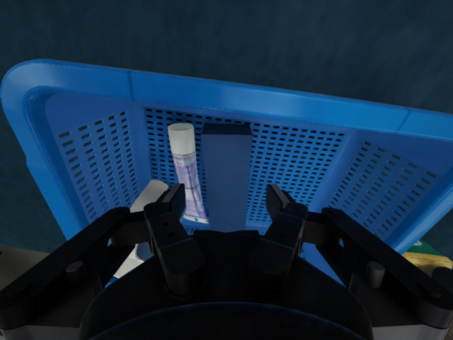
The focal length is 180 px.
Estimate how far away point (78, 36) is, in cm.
18.2
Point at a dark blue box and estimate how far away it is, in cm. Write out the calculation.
Pixel: (226, 171)
Opposite edges: (205, 177), (248, 177)
Span in the image = 248 - 205 = 43 px
Physical span ≈ 5.3 cm
Depth = focal length × physical span / span in the image = 180 × 5.3 / 43 = 22.2 cm
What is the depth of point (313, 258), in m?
0.289
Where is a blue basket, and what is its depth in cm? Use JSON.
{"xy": [40, 110], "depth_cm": 12.2}
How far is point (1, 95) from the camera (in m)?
0.111
